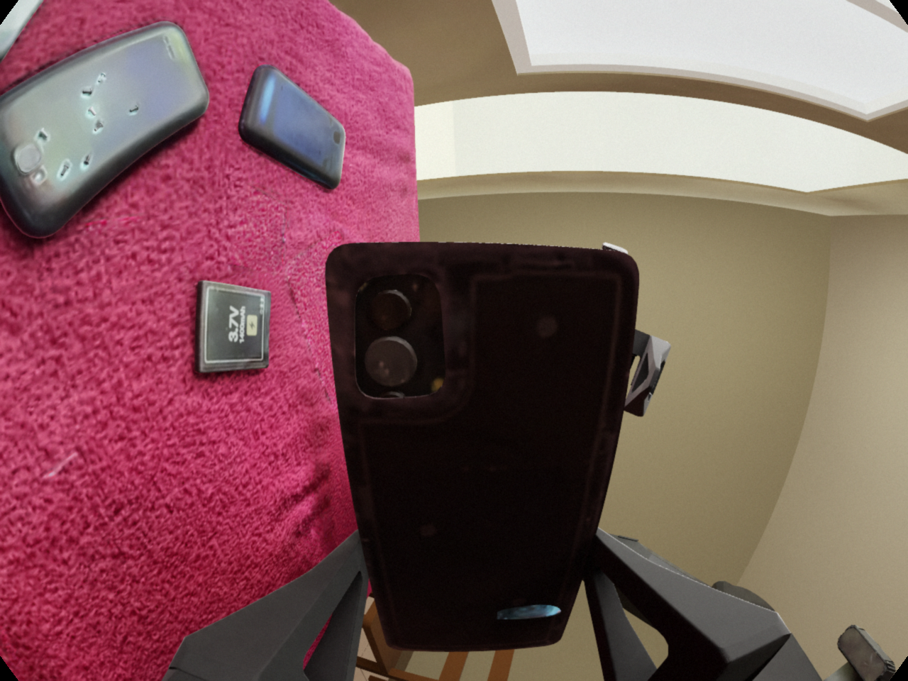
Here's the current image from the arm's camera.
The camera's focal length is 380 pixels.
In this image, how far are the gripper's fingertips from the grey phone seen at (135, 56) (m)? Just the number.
0.242

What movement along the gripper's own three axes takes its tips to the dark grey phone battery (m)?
0.128 to the left, 0.058 up, 0.083 forward

